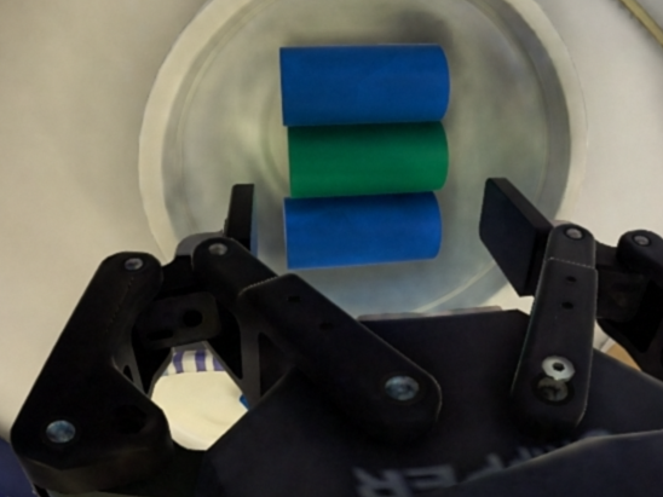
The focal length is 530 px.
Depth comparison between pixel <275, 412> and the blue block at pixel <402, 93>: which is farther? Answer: the blue block at pixel <402, 93>
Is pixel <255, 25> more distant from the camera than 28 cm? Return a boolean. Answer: false
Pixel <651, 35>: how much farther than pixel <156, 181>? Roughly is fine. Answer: 5 cm
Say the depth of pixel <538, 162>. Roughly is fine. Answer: 19 cm
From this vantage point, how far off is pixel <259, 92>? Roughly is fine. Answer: 20 cm
